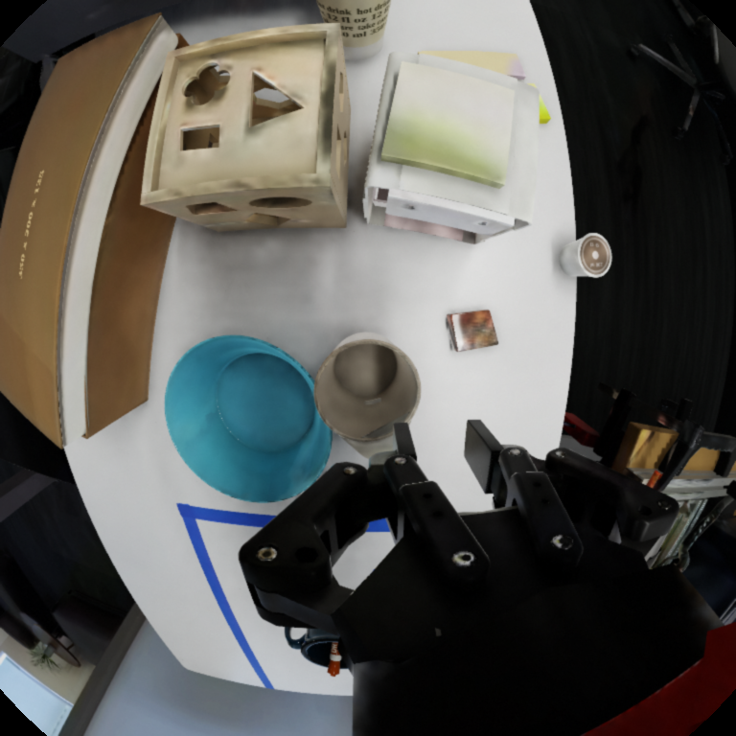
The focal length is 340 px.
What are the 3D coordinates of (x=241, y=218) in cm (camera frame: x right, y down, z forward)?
(-11.3, -13.4, 26.8)

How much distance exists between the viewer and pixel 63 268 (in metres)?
0.18

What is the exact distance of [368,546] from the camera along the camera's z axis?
1.354 ft

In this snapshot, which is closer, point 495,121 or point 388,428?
point 495,121

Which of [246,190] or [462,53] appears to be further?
[462,53]

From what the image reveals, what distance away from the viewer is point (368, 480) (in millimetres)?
118

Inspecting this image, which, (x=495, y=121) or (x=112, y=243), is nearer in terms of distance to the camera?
(x=495, y=121)

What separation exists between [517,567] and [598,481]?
0.05 m

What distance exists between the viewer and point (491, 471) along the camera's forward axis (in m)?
0.13

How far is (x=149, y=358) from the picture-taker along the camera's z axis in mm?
351

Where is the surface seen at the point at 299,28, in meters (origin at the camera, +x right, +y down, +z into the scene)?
(-0.050, -0.246, 0.151)

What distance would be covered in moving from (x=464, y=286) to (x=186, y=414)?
32.5cm

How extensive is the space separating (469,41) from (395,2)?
4.42 inches

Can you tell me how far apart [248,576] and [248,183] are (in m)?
0.21

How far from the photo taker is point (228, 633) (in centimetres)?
48.4

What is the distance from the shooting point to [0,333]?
211 mm

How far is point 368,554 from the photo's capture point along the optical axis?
0.42 m
